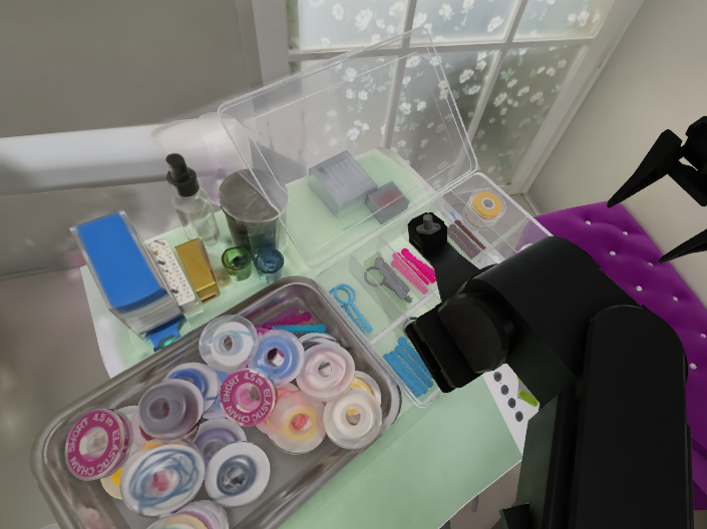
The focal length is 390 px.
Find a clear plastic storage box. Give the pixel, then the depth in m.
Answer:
(376, 148), 0.483 m

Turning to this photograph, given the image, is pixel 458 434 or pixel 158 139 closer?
pixel 458 434

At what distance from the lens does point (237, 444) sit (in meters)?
0.349

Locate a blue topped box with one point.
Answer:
(124, 248)

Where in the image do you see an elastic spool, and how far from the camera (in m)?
[301, 423], 0.371 m

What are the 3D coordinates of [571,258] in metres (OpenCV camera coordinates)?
(0.125, -0.001, 0.217)

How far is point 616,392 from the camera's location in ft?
0.529

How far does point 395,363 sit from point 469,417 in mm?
108

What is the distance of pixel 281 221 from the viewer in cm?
42.0

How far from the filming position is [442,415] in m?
0.415

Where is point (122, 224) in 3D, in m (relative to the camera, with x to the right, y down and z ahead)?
(-0.203, -0.030, 0.375)

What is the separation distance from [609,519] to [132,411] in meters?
0.375

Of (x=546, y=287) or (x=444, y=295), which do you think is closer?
(x=546, y=287)

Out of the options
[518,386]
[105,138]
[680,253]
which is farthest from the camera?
[105,138]

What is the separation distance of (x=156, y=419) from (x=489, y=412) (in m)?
0.343

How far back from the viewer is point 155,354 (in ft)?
1.237

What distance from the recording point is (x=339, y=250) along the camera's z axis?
1.504 feet

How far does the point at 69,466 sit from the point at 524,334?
1.230 feet

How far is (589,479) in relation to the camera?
0.471 ft

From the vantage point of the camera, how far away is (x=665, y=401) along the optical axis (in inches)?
6.15
